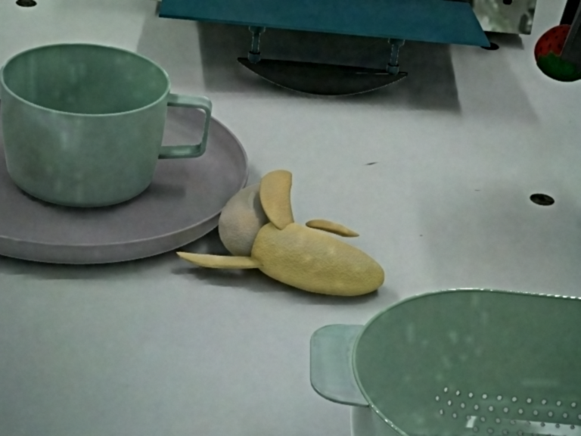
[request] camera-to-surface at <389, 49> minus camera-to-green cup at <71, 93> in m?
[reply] 0.258 meters
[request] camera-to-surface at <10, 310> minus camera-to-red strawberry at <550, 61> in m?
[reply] -0.158 meters
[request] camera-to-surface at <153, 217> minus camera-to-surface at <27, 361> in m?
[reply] 0.164 meters
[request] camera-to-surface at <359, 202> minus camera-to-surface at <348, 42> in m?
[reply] -0.270 meters
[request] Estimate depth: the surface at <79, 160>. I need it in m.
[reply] 1.110 meters
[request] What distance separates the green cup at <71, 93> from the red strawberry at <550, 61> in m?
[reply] 0.370 meters
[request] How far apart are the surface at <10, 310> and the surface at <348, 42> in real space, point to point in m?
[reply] 0.556 meters
